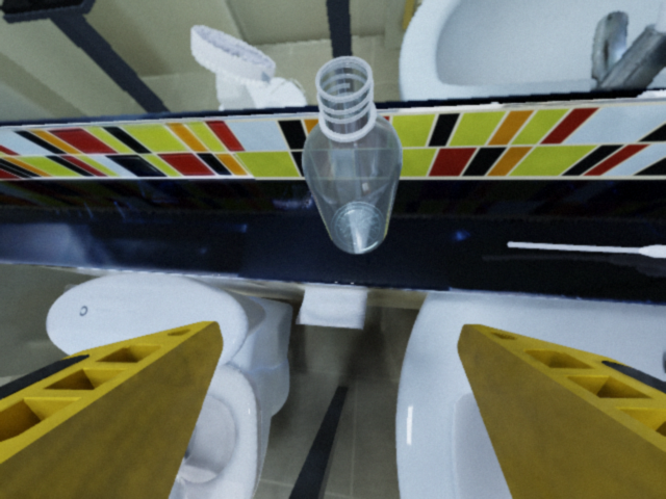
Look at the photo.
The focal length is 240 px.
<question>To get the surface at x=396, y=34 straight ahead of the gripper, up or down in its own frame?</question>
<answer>up</answer>
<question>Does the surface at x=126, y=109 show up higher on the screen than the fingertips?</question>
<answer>yes</answer>
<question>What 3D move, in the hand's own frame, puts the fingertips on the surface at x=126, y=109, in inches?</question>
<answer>left by 7.3in, up by 3.6in, forward by 6.6in</answer>
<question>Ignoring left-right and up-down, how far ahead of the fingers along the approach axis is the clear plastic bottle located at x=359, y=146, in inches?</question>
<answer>2.7in</answer>
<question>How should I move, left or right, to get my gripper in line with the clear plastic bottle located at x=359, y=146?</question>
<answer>right</answer>
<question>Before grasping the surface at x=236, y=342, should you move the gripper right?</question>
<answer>no</answer>
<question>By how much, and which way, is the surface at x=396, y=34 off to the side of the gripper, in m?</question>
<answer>right by 0.032m</answer>
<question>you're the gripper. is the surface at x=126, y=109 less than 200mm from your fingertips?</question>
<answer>no</answer>
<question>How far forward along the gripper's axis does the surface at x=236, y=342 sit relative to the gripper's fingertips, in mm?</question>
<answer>233mm</answer>
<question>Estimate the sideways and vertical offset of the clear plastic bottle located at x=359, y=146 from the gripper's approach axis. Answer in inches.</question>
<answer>right by 0.4in, up by 2.6in</answer>
